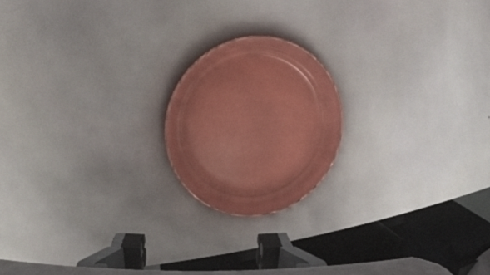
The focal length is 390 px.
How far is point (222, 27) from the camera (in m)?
0.400
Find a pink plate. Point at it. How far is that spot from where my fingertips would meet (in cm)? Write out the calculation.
Where the fingertips would meet: at (201, 245), depth ≈ 19.5 cm
Pink plate: at (226, 115), depth ≈ 42.0 cm
Ahead = object depth - fingertip depth = 42.0 - 19.5 = 22.5 cm
Right of the fingertips ≈ 2.9 cm
Down from the fingertips ≈ -7.8 cm
Distance = √(ahead² + right² + down²) = √(22.5² + 2.9² + (-7.8)²) = 24.0 cm
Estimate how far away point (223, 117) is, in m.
0.420
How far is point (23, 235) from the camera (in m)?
0.429
